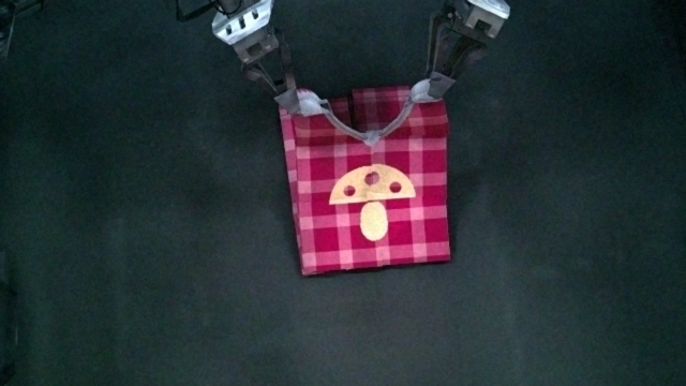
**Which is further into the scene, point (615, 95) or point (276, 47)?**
point (615, 95)

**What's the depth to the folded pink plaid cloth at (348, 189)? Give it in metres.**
1.49

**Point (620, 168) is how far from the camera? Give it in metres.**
1.56

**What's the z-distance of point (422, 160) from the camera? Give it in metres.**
1.48

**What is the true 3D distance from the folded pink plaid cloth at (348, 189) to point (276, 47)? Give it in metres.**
0.21

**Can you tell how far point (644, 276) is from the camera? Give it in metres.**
1.50

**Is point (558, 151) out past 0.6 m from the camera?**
yes

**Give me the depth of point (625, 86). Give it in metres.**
1.61

